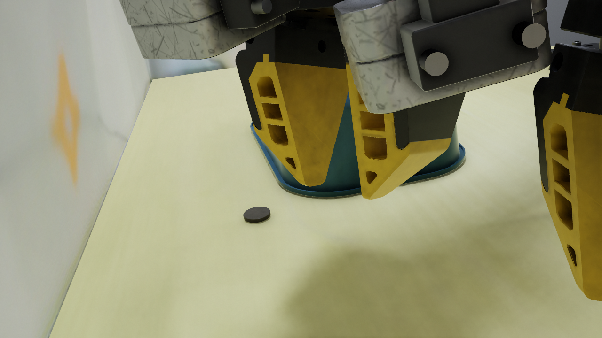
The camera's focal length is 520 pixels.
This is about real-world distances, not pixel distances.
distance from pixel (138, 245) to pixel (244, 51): 175 mm.
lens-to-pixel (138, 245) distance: 346 mm.
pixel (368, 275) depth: 286 mm.
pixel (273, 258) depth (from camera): 312 mm.
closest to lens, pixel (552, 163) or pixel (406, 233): Pixel (552, 163).
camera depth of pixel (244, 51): 233 mm.
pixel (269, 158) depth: 459 mm.
